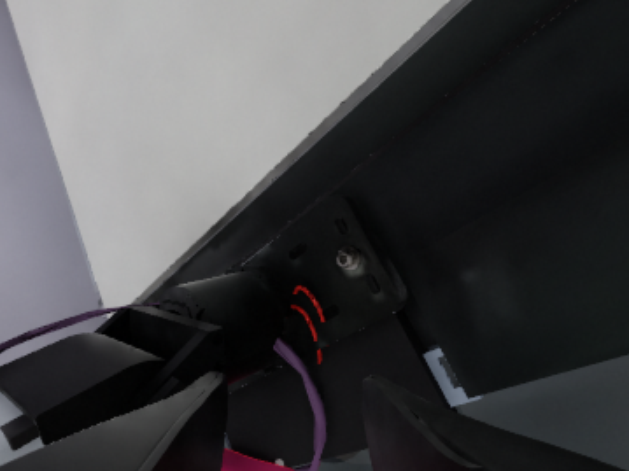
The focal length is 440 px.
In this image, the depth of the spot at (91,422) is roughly 0.167 m.
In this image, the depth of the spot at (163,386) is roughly 0.181 m.
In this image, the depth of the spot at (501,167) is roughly 0.201 m.
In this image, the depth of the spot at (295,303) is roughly 0.264 m.
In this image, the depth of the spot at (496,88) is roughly 0.199 m.
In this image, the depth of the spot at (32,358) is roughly 0.199 m.
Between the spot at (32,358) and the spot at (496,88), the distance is 0.248 m.
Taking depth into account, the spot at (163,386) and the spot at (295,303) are 0.100 m apart.
